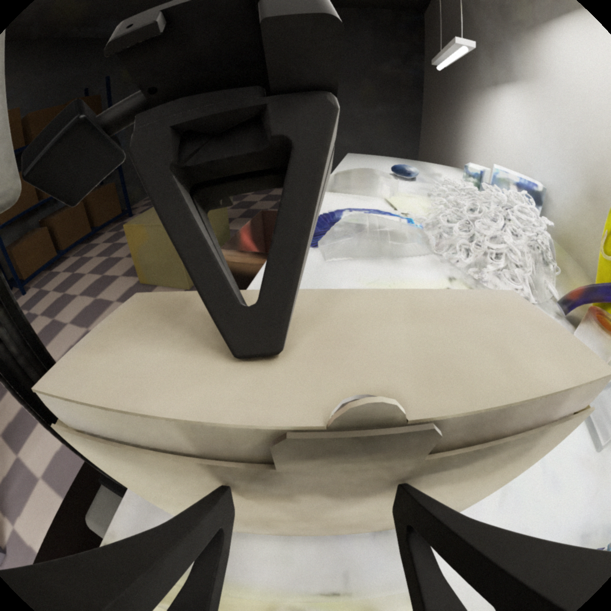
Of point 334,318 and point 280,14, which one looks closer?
point 280,14

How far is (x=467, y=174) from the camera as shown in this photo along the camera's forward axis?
972mm

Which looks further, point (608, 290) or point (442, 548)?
point (608, 290)

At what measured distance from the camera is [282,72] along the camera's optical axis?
5.8cm

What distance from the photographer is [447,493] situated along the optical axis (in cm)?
9.8

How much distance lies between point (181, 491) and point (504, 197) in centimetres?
66.2

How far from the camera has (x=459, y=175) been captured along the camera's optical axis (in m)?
1.361

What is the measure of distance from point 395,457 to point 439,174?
161.3cm

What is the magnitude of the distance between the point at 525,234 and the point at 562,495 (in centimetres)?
43.7

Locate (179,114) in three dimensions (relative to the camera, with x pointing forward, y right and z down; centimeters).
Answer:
(6.5, -3.8, -5.7)

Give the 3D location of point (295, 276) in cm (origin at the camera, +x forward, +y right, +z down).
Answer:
(7.7, -0.3, -0.8)

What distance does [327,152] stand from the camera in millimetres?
71

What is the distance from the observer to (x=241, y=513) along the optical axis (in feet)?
0.359

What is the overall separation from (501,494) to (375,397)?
0.254 m

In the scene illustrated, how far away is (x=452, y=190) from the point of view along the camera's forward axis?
78.1 centimetres

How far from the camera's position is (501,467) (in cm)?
8.4

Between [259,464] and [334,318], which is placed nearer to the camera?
[259,464]
